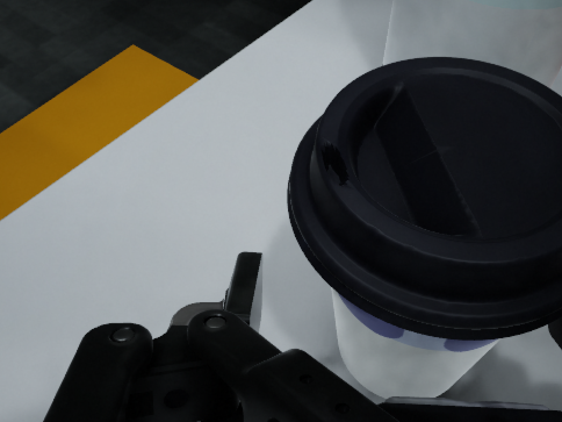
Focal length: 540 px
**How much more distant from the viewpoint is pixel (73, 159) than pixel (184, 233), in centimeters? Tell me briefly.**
Looks like 101.6cm.

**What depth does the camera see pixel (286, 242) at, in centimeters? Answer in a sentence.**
It's roughly 24.2cm from the lens.

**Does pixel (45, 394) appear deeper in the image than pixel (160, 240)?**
No

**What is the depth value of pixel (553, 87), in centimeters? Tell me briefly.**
About 29.8cm.

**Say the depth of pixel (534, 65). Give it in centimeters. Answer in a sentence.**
It's 23.6cm away.

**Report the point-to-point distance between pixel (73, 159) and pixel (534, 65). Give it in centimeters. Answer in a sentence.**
They're about 119.2cm apart.

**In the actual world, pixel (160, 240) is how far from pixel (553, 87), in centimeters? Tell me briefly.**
Somewhere around 22.8cm.

